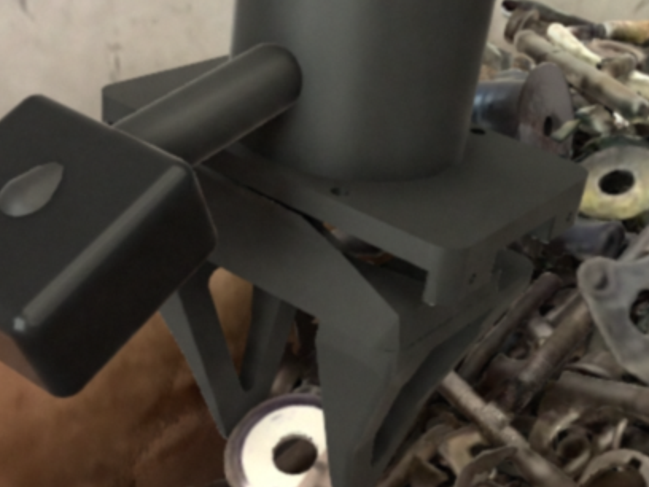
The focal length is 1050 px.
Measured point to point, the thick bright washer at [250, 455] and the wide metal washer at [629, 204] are 0.171 meters apart.
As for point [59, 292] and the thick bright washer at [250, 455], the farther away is the thick bright washer at [250, 455].
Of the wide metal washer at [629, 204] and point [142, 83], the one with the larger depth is the wide metal washer at [629, 204].
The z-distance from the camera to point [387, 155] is 0.223 meters.
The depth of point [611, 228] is 0.360 meters.
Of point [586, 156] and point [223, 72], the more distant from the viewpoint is point [586, 156].
